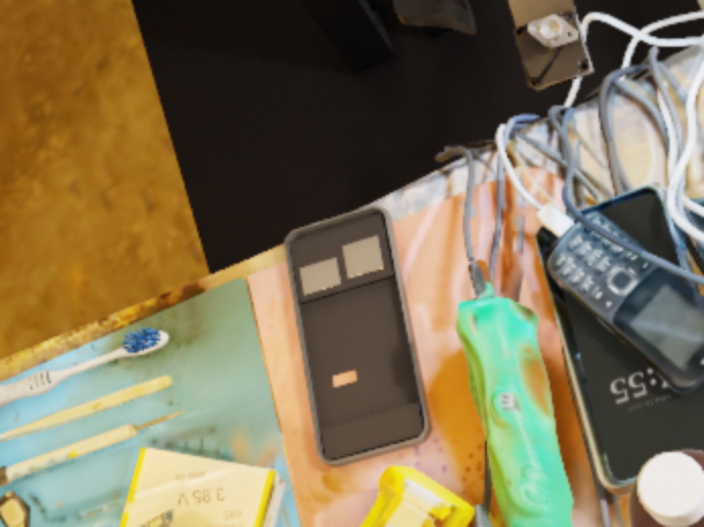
Checking: how far is the black keypad phone at [646, 313] from my camera right now (millimeters)? Number only.
Answer: 751
Straight-line distance, point [542, 525] to the black keypad phone at [646, 313] (millimeters)? Number only.
Answer: 127
So how far away from us is point [309, 199] in this picture (millimeters)? Number only.
Answer: 1567
